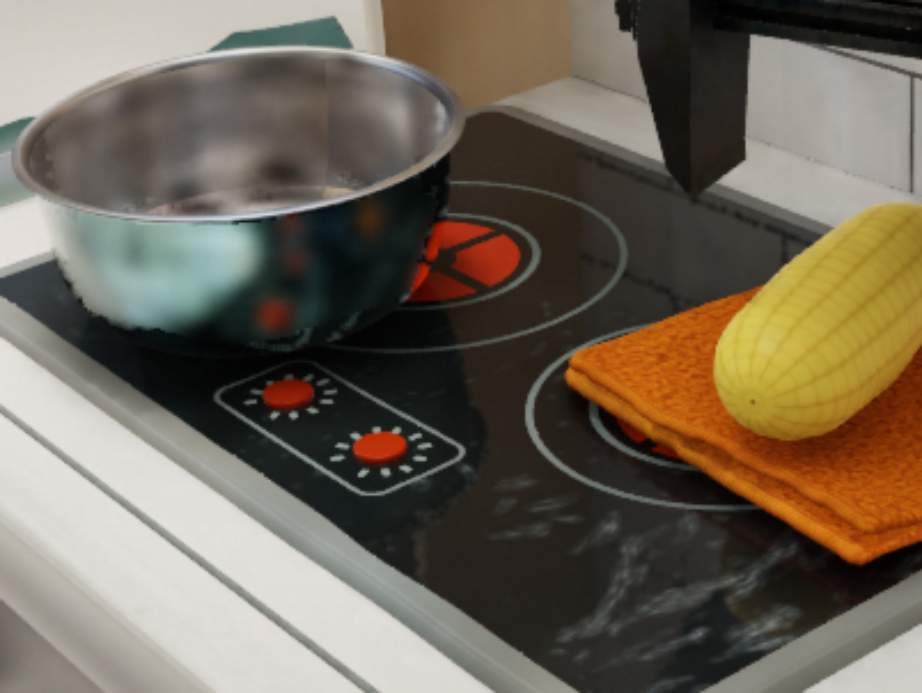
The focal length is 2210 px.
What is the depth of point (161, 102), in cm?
61.6
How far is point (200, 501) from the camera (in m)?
0.492
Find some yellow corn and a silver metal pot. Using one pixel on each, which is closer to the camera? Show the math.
Yellow corn: at (794, 338), depth ~ 45.5 cm
Silver metal pot: at (262, 191), depth ~ 62.3 cm
Comparison: 45.5 < 62.3
Answer: yellow corn
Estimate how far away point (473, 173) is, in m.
0.644
